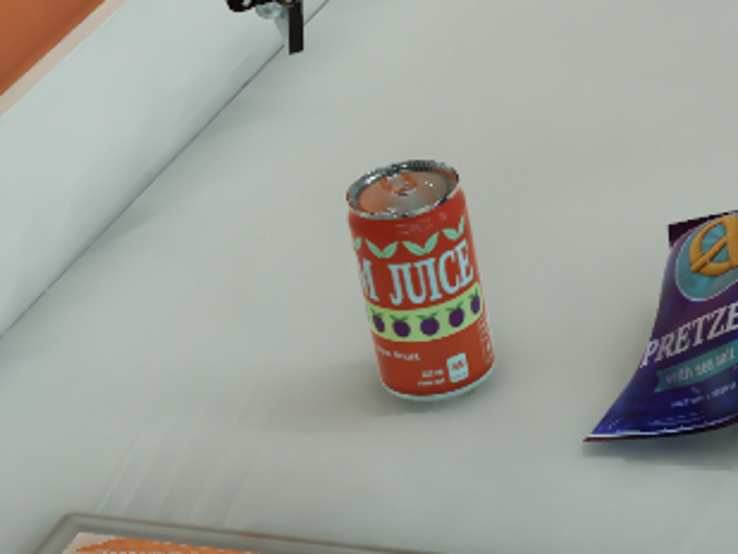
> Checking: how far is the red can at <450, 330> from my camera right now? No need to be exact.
~4 feet.
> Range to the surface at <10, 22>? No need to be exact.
~5 feet.
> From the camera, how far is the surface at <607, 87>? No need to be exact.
~5 feet.
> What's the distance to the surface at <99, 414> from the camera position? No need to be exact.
~5 feet.
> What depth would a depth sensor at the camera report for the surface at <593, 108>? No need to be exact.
~5 feet.
